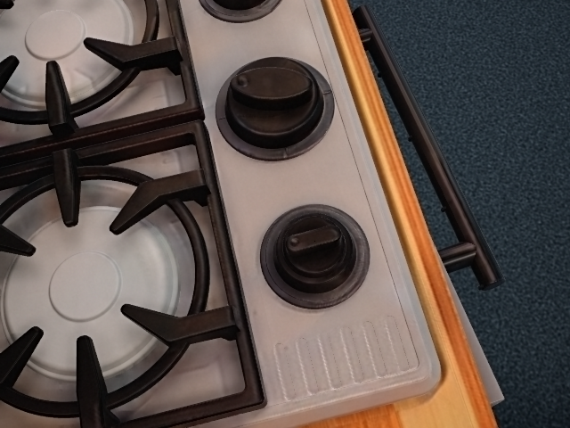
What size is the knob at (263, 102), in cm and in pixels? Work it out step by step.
Physical size ≈ 4.9 cm
Endpoints: (225, 102), (323, 102)
Size in pixels = 323 - 225 = 98 px
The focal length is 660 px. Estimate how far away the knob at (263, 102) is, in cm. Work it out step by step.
Depth = focal length × physical size / size in pixels = 660 × 4.9 / 98 = 33.0 cm
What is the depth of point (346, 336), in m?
0.289
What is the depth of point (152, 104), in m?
0.343
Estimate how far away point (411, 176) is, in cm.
93.9
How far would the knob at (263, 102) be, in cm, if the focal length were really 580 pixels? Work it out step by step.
Depth = focal length × physical size / size in pixels = 580 × 4.9 / 98 = 29.0 cm
